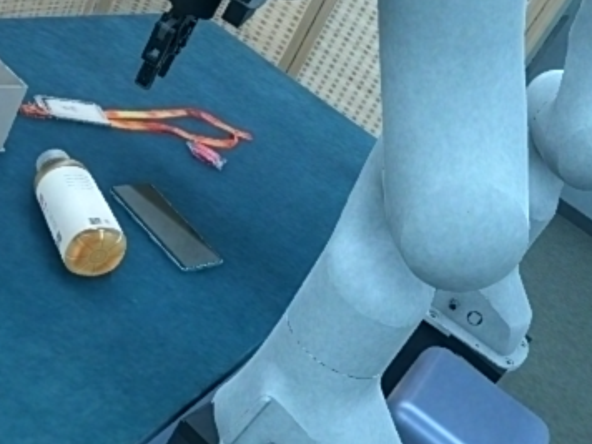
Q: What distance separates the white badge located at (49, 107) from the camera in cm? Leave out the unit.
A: 114.2
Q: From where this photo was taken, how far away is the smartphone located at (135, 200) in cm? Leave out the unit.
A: 104.0
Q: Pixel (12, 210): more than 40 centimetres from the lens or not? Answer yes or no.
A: Yes.
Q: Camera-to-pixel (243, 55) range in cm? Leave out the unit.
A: 173.8
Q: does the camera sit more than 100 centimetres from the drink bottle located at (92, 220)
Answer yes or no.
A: No.
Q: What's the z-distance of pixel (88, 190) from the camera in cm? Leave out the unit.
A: 90.4
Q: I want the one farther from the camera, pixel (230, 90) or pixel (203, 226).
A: pixel (230, 90)
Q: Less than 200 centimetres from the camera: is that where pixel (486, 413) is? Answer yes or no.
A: Yes.
